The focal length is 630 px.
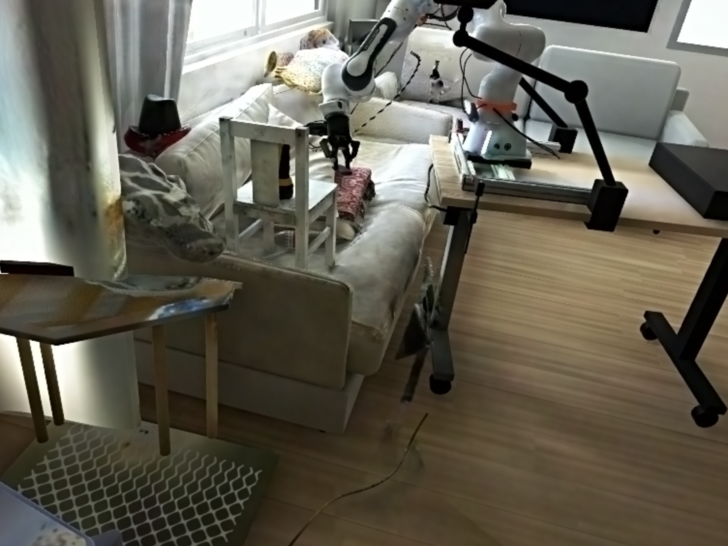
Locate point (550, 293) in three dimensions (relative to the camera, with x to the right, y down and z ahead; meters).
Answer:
(0.871, 0.100, 3.009)

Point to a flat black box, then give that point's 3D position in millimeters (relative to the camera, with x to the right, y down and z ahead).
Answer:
(712,180), at (1056, -279, 1993)

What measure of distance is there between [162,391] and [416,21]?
4.723 feet

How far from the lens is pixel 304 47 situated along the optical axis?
11.398 feet

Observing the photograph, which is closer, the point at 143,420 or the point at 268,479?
the point at 268,479

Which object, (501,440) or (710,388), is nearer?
(501,440)

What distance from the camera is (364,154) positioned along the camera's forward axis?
3330mm

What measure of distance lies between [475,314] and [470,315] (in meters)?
0.026

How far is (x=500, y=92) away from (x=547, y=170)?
354mm

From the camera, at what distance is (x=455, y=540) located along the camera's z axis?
1.708m

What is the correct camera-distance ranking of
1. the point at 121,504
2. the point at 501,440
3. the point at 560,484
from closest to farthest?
1. the point at 121,504
2. the point at 560,484
3. the point at 501,440

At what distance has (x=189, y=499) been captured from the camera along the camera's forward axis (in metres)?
1.699

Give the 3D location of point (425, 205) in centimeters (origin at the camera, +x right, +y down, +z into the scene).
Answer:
(26.3, -28.9, 276.0)

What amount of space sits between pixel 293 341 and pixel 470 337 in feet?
3.383

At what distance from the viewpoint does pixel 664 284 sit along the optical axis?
3.242 meters

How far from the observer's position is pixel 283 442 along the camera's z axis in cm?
194.2

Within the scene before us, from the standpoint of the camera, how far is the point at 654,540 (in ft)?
5.915

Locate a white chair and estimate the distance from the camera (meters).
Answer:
(254, 198), 1.858 meters

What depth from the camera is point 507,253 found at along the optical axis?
3.341 metres
